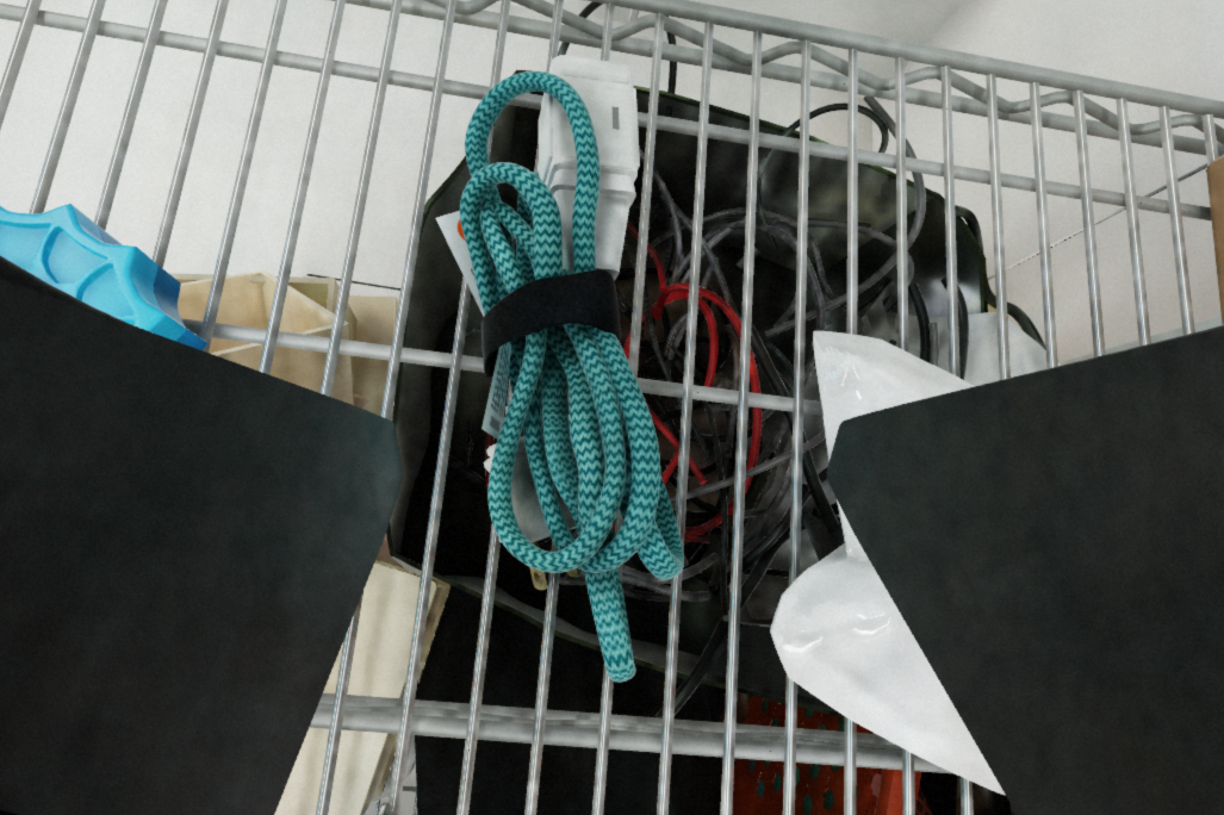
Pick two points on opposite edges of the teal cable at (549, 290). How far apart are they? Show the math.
True size ≈ 14.2 cm
Edges: (527, 71), (579, 575)
Apparent size = √((579 - 527)² + (575 - 71)²) = 507 px
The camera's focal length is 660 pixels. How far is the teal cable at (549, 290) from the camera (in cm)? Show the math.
Depth = focal length × true size / apparent size = 660 × 14.2 / 507 = 18.5 cm
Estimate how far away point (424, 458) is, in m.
0.42
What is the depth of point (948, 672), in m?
0.08
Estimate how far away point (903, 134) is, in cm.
26.1
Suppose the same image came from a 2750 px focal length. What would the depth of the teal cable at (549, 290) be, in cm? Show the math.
Depth = focal length × true size / apparent size = 2750 × 14.2 / 507 = 77.0 cm
